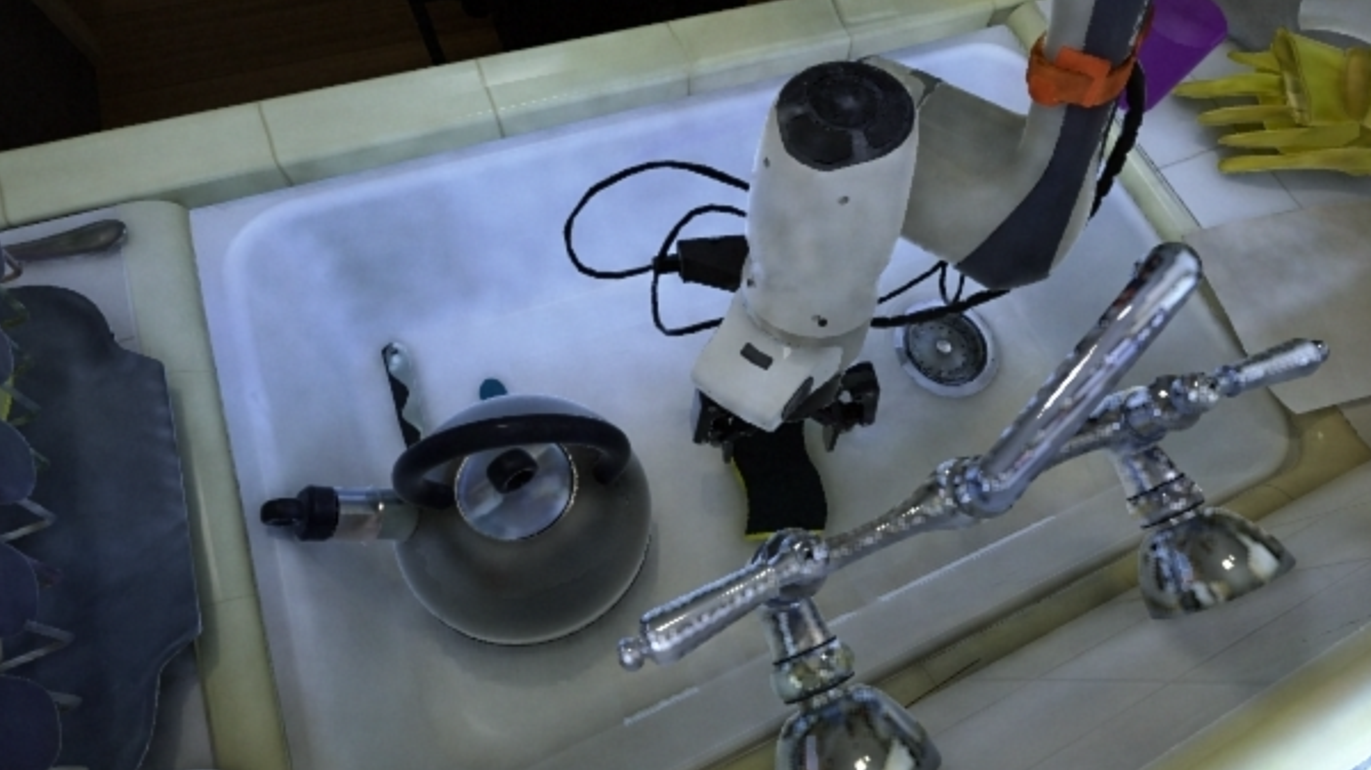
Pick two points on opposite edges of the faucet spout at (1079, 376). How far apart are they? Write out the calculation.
Real size ≈ 16.4 cm
Edge pixels: (966, 509), (1191, 246)
Size in the image = √((1191 - 966)² + (509 - 246)²) = 346 px
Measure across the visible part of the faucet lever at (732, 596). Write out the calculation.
Real size ≈ 8.2 cm
Edge pixels: (619, 662), (826, 543)
Size in the image = √((826 - 619)² + (662 - 543)²) = 239 px
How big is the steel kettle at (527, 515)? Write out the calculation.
Real size ≈ 18.6 cm
Edge pixels: (413, 592), (632, 446)
Size in the image = √((632 - 413)² + (592 - 446)²) = 263 px
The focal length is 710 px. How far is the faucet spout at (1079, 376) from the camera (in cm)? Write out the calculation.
Distance from the camera = focal length × real size / size in the image = 710 × 16.4 / 346 = 33.7 cm
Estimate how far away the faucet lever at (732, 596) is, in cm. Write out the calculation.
Distance from the camera = focal length × real size / size in the image = 710 × 8.2 / 239 = 24.4 cm
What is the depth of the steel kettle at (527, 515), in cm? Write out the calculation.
Distance from the camera = focal length × real size / size in the image = 710 × 18.6 / 263 = 50.2 cm
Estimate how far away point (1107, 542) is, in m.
0.521
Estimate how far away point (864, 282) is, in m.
0.396
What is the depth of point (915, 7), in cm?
66.2
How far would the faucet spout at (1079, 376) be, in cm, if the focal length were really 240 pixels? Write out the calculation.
Distance from the camera = focal length × real size / size in the image = 240 × 16.4 / 346 = 11.4 cm
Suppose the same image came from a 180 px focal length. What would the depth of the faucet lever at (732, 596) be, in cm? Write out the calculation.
Distance from the camera = focal length × real size / size in the image = 180 × 8.2 / 239 = 6.2 cm
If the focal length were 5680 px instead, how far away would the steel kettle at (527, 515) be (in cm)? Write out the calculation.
Distance from the camera = focal length × real size / size in the image = 5680 × 18.6 / 263 = 401.7 cm
